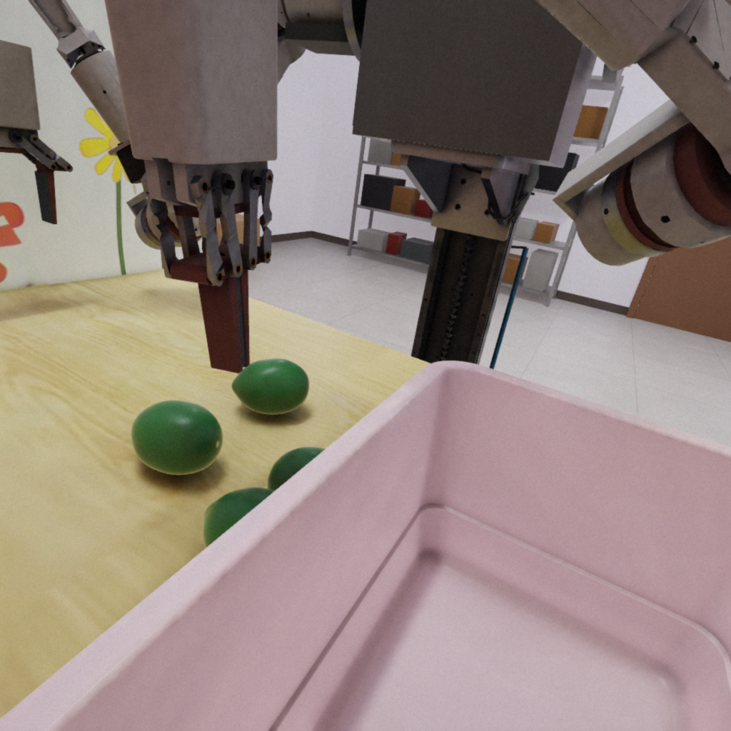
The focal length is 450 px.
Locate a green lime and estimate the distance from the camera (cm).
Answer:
[195,443], 33.2 cm

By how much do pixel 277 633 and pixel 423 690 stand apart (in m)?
0.12

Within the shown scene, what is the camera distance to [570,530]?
269 millimetres

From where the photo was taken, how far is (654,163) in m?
0.27

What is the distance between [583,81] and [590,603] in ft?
1.97

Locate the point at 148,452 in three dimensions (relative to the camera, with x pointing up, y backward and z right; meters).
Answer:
(-0.064, -0.334, -0.160)

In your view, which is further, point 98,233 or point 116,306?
point 98,233

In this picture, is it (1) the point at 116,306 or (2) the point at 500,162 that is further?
(1) the point at 116,306

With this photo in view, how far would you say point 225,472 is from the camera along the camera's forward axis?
37.2 centimetres

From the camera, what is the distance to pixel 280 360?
0.45 m

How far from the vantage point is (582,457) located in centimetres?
25.8

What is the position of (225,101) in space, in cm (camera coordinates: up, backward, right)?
(12.1, -20.8, -6.4)

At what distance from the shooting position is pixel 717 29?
0.696 feet

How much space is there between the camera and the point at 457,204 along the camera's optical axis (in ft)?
2.64

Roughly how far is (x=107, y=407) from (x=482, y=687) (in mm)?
384

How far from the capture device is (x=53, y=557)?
27.9cm

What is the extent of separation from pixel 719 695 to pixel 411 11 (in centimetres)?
68.4
